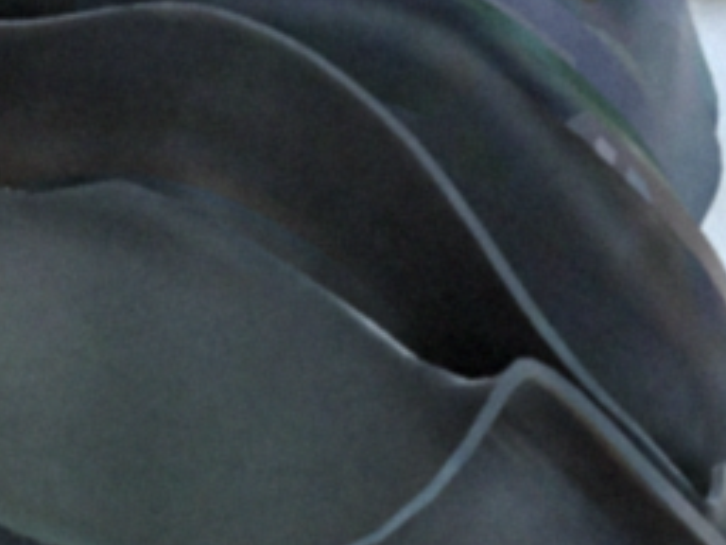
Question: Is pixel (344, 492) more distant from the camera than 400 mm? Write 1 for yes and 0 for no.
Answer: 0

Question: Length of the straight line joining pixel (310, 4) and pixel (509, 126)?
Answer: 30 mm

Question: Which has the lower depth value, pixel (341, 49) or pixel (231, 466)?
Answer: pixel (231, 466)

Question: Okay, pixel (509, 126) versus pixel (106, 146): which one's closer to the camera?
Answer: pixel (106, 146)

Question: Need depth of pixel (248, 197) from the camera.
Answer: 240 mm

